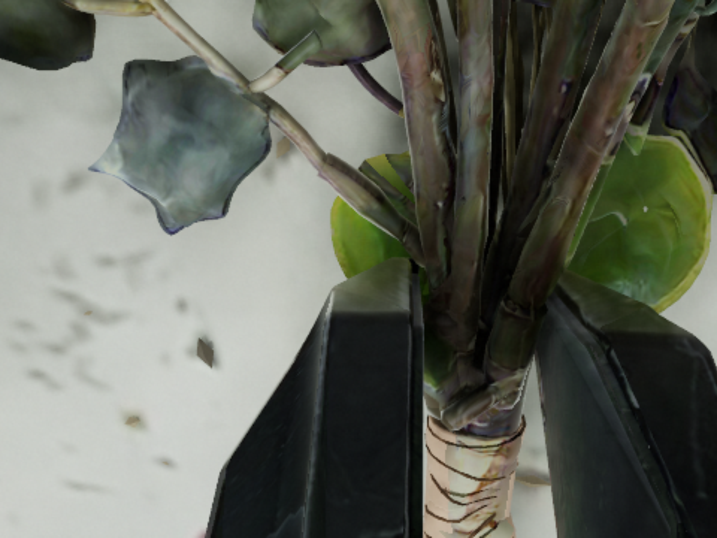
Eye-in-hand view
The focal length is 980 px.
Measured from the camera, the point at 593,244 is 4.6 inches away.
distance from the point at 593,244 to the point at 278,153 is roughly 1.7 inches
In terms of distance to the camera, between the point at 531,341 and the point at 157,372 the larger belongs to the point at 157,372.
